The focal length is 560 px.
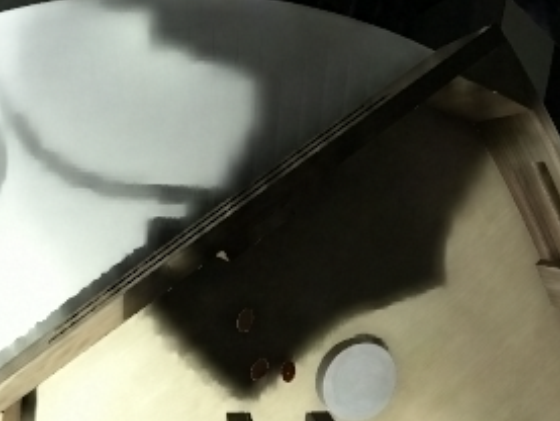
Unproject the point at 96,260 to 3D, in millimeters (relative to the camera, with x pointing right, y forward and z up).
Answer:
(-80, 233, -21)

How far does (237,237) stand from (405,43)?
149 millimetres

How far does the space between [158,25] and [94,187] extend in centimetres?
8.0

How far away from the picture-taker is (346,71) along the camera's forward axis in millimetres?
268

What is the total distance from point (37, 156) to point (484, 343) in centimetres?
24.6

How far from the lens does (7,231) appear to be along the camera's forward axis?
0.222m

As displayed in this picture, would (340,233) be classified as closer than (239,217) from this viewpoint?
No

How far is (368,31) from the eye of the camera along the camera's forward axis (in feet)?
0.894

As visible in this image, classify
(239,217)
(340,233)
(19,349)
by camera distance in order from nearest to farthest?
(239,217)
(19,349)
(340,233)

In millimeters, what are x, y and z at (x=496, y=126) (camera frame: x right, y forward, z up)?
(111, 271, 44)

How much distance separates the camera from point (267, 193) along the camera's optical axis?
20.2 centimetres

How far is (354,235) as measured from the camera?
0.871 ft

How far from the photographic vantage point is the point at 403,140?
27.4 cm

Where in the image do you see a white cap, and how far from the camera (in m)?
(370, 385), 0.257 m

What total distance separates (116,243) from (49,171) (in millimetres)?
44

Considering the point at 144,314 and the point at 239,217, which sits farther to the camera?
the point at 144,314

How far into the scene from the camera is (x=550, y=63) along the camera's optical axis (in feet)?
5.427

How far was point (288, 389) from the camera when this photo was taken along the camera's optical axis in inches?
10.07
